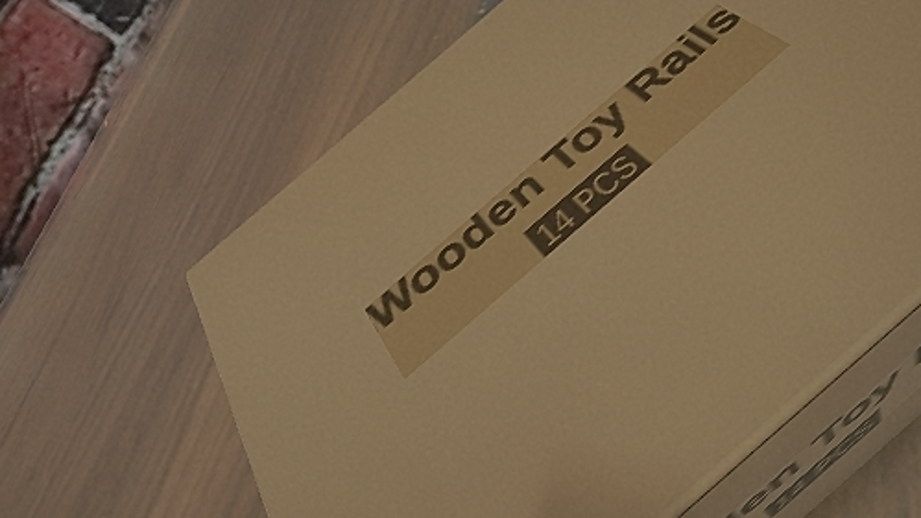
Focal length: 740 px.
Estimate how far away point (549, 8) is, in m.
0.213
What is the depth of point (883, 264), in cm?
13.5
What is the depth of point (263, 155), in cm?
35.8
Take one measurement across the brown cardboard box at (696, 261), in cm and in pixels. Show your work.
Real size ≈ 15.3 cm
Opposite edges: (485, 16), (867, 460)
Size in pixels = √((867 − 485)² + (460 − 16)²) = 586 px
